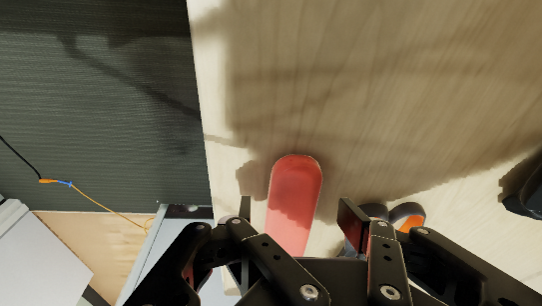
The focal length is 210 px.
- Which one is less deep in the scene, the red sleeve located at 296,193 or pixel 298,8?
A: the red sleeve located at 296,193
B: pixel 298,8
- B
- How far back from the lens is pixel 220,164?
A: 8.8 cm
B: 15.9 cm
C: 4.8 cm
- B
- Can you tell how far pixel 196,110 is from the camera?
A: 47.8 cm
B: 94.7 cm
- B
- At what distance from the camera does pixel 127,159 appear?
A: 109.3 cm
B: 238.9 cm
- A
- Which is at less depth: pixel 290,43 or pixel 95,149?
A: pixel 290,43
B: pixel 95,149
- A
- Need depth of pixel 230,244 from the camera.
A: 5.1 cm
B: 10.8 cm
- B
- Could you tell me how far apart pixel 230,244 and the red sleeve located at 296,193 really are?
A: 13.8 cm
B: 29.3 cm
C: 3.1 cm
D: 6.5 cm
- D
- what is distance between pixel 220,164 and pixel 298,8
A: 23.3 cm
B: 10.9 cm
C: 5.1 cm
- B
